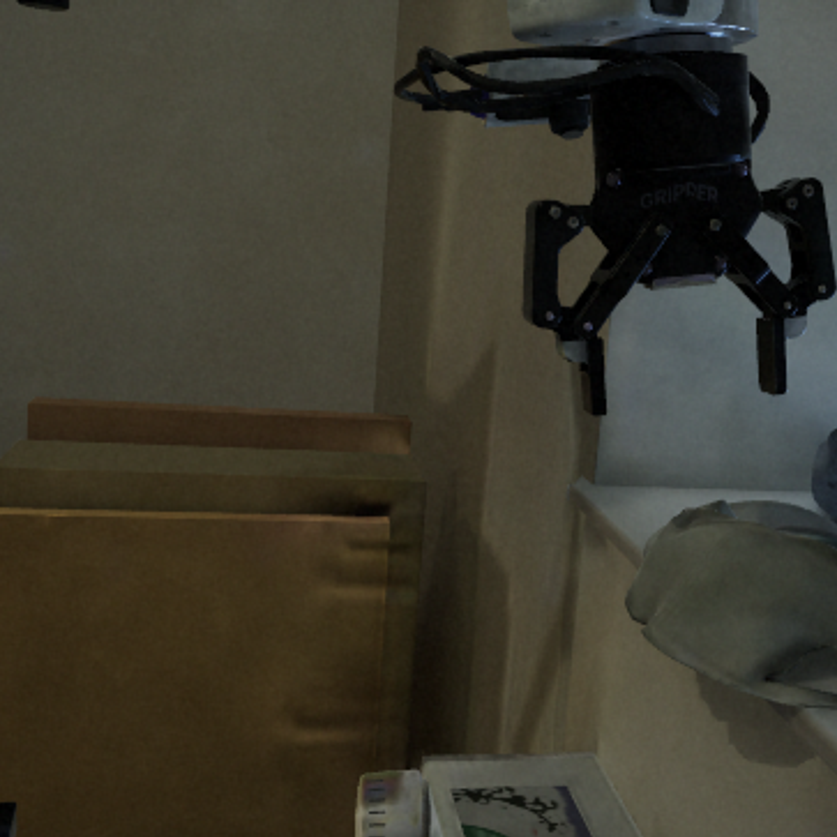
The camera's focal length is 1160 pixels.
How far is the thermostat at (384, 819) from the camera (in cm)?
71.7
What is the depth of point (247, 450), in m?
1.278
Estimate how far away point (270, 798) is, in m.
1.202
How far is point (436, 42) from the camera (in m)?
1.774
